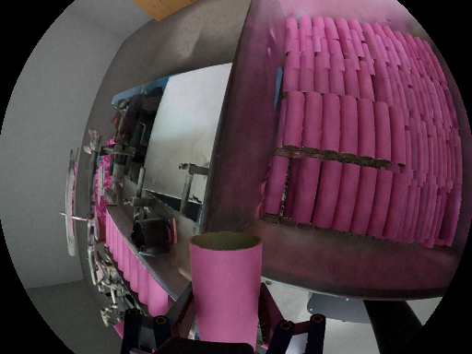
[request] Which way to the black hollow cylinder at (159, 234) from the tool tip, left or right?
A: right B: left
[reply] B
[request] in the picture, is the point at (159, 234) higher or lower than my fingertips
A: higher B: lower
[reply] A
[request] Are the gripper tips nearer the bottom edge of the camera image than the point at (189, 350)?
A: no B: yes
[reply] A
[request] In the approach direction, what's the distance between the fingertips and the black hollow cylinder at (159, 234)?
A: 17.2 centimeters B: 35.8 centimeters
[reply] A
